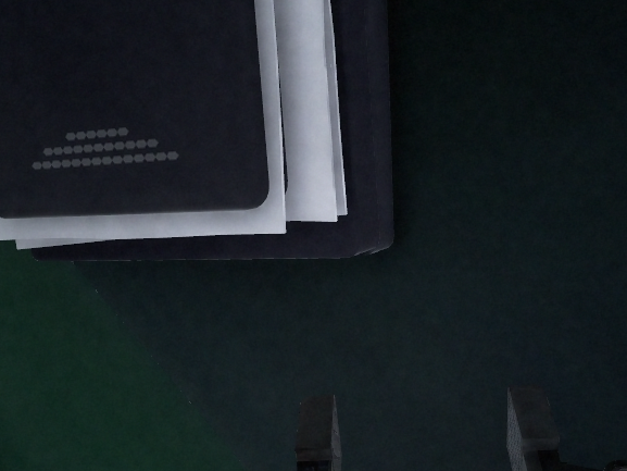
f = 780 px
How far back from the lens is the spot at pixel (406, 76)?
The camera is 30.8 centimeters from the spot at pixel (406, 76).
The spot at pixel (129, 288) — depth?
It's 38.6 centimeters away.
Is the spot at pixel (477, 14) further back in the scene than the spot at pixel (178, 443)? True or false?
False.
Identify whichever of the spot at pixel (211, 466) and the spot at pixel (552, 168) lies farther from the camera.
I'd go with the spot at pixel (211, 466).
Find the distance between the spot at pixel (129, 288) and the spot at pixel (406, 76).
Somewhere around 17.4 centimeters.
